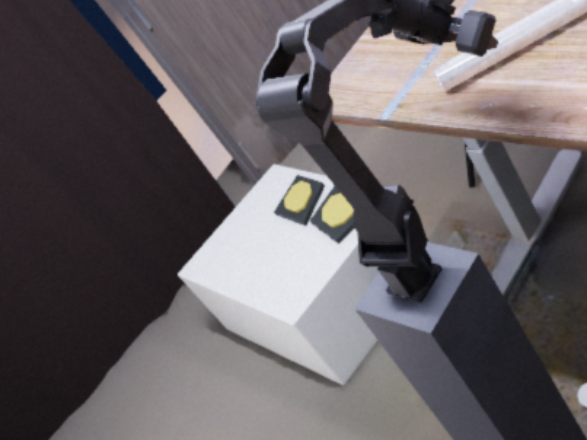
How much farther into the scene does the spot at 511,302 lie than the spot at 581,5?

approx. 82 centimeters

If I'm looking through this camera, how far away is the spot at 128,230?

approx. 279 centimeters

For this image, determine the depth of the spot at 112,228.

approx. 274 centimeters

